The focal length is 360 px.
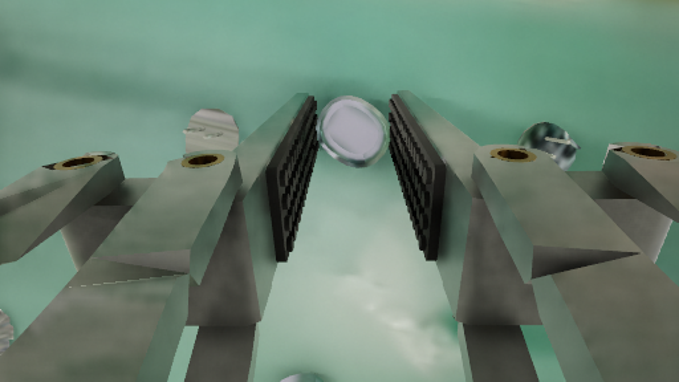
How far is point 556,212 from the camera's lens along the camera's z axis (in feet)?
0.115

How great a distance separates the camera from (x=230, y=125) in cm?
14.6

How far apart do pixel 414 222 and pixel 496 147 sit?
0.094 feet

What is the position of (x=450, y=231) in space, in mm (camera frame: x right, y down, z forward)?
(19, 7, 60)

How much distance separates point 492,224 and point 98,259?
4.5 cm

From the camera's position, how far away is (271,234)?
0.067m

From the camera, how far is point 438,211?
0.216 ft

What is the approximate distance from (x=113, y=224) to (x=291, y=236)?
0.031 metres

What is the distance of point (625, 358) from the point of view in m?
0.020

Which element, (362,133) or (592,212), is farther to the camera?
(362,133)

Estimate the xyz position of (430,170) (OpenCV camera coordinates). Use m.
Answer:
(0.016, -0.004, 0.065)

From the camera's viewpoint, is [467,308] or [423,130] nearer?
[467,308]

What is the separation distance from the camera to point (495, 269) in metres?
0.053

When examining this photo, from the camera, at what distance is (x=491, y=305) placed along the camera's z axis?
0.182 ft

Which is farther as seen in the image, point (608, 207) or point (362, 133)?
point (362, 133)

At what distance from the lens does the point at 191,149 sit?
0.489ft
